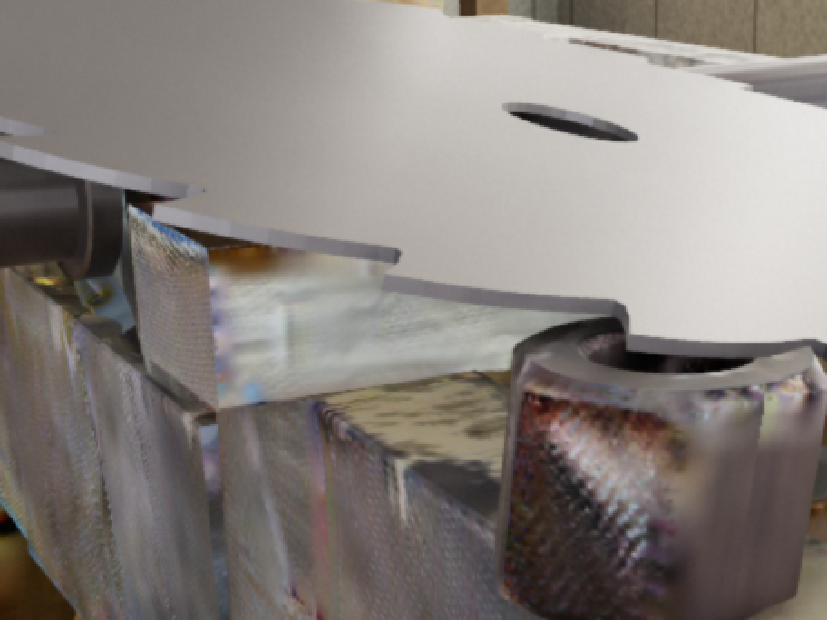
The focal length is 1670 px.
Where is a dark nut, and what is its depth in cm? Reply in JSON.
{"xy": [630, 495], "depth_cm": 21.2}
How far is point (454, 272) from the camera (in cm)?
21.9
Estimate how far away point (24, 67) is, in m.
0.279
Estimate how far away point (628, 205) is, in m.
0.287
